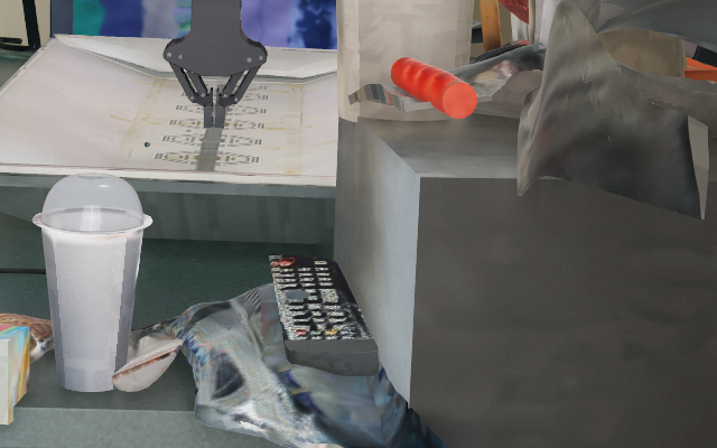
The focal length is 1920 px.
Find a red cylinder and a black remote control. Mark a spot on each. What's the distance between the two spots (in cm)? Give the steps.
Red cylinder: at (464, 96), depth ≈ 101.5 cm
Black remote control: at (327, 335), depth ≈ 109.7 cm
Offset in the image plane ≈ 15.0 cm
Depth offset = 109.7 - 101.5 = 8.2 cm
Straight-line distance = sqrt(offset in the image plane^2 + depth offset^2) = sqrt(15.0^2 + 8.2^2) = 17.1 cm
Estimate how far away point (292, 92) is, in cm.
206.4
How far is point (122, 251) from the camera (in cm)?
111.9
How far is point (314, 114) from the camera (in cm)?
191.1
